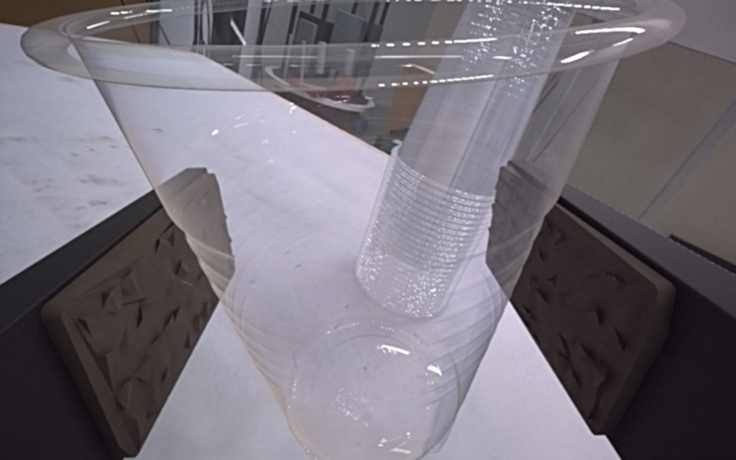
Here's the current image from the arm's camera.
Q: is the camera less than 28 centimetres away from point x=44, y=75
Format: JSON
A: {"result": false}
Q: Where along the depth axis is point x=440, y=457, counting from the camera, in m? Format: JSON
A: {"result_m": 0.156}
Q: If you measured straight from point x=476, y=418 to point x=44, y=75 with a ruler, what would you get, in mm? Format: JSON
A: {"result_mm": 486}
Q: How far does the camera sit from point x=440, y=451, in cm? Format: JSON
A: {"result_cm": 15.8}
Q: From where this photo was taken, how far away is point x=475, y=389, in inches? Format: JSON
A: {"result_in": 7.7}
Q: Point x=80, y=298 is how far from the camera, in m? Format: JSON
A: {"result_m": 0.038}
